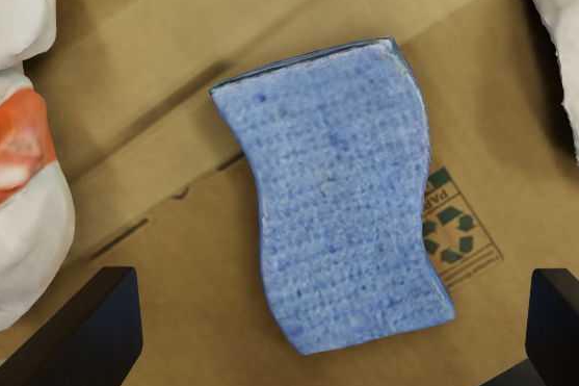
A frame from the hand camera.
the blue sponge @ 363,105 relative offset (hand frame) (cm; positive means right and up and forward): (1.1, 3.6, 5.0)
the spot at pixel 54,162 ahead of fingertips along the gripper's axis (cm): 5.0
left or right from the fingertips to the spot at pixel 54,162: left
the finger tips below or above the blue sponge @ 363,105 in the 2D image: below
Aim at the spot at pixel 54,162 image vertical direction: up
